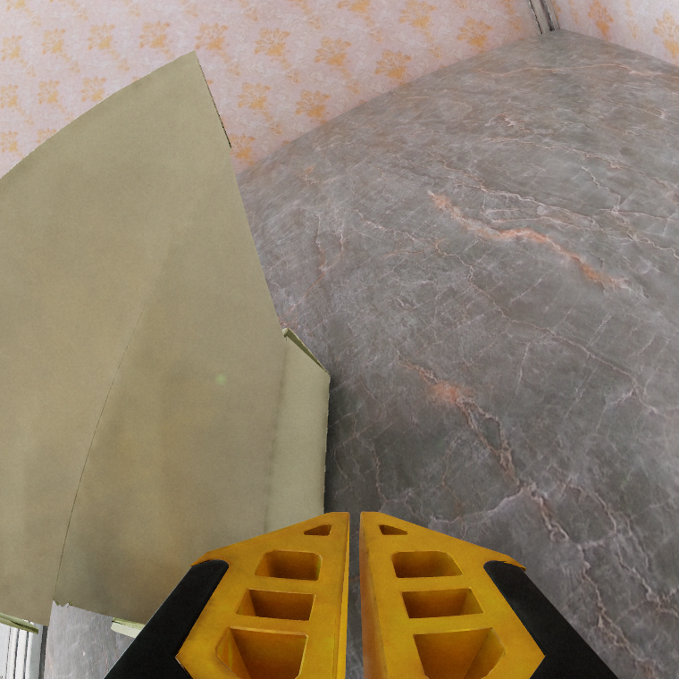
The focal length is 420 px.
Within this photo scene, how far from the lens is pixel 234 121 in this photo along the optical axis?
60.9 cm

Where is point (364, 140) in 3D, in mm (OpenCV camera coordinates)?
(26, -234, 450)

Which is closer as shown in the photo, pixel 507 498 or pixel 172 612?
pixel 172 612

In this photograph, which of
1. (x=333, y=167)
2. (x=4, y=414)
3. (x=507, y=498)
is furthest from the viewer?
(x=333, y=167)

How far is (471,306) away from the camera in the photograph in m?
0.21

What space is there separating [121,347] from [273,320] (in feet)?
0.38

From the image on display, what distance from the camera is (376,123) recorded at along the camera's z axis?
0.47 meters

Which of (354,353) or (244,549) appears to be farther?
(354,353)

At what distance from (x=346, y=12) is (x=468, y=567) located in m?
0.68

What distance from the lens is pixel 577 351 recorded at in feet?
0.54

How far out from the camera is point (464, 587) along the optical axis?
2.04 inches

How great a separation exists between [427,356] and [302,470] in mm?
85

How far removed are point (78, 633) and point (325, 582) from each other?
307 millimetres

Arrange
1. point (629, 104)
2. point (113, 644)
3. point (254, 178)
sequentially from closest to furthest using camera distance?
point (113, 644) → point (629, 104) → point (254, 178)

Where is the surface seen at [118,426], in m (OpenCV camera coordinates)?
(-0.041, 0.015, 0.068)

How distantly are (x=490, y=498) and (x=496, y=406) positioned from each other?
4.2cm

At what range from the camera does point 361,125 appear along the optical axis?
1.619 ft

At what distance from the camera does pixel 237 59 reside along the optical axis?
53.1 centimetres

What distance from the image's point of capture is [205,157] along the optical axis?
11.5 cm

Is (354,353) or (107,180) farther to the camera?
(354,353)

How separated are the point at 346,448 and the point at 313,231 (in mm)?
221

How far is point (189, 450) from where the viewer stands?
0.316 ft

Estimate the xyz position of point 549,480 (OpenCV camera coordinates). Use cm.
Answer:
(8.1, 5.4, 13.9)
